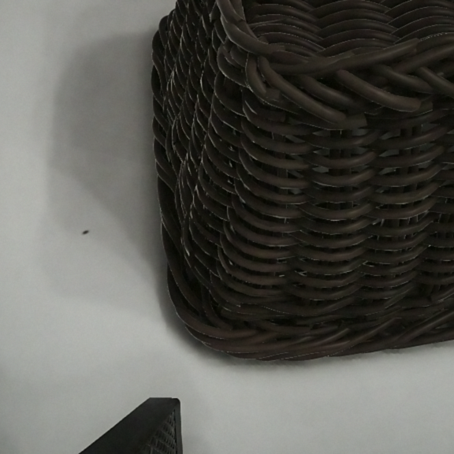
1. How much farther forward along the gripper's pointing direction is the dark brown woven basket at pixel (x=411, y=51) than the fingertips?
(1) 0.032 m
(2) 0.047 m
(2) 0.047 m
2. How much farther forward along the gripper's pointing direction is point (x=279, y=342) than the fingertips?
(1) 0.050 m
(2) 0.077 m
(2) 0.077 m
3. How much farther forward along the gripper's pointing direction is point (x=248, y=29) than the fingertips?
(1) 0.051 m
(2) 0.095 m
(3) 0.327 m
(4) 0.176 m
(1) 0.051 m
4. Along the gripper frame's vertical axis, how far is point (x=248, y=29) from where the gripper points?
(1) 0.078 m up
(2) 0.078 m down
(1) 0.078 m up
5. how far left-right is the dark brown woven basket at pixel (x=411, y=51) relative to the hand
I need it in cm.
2.0 cm right.
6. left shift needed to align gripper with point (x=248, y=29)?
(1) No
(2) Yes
(2) Yes
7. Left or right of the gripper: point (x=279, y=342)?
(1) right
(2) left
(2) left
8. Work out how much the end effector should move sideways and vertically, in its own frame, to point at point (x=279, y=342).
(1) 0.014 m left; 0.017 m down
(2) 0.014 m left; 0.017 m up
(1) 0.014 m left; 0.017 m down
